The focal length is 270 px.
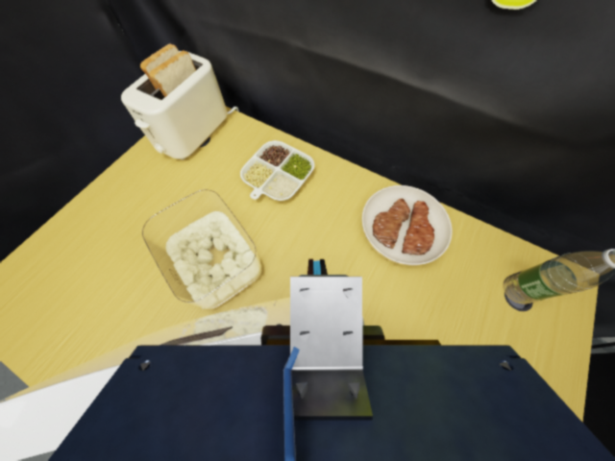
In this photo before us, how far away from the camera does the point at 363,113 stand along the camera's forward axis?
74.1 centimetres

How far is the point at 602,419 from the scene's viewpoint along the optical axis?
86.6cm

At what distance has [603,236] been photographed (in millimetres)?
686

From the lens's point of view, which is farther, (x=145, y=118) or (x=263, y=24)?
(x=263, y=24)

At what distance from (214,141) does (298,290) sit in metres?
0.776

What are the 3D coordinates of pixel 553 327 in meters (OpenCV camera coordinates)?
(0.517, 0.203, 0.559)

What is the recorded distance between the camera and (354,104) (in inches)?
28.89

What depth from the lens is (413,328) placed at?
556 millimetres

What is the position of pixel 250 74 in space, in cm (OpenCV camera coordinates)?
(-17.1, -46.6, 79.5)

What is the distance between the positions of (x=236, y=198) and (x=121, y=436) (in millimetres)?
640

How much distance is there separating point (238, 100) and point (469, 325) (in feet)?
3.091

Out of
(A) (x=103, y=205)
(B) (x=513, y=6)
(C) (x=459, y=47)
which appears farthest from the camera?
(A) (x=103, y=205)

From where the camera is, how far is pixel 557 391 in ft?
1.670

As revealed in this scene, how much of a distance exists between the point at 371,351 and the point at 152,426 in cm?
8.0

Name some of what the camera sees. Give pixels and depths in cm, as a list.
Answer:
- white divided dish (278,171): 70.3 cm
- clear bottle (587,264): 42.2 cm
- white toaster (198,102): 67.5 cm
- white round plate (380,200): 67.7 cm

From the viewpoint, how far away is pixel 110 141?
1.031 metres

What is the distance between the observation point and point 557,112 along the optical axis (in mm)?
503

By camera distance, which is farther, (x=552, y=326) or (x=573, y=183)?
(x=573, y=183)
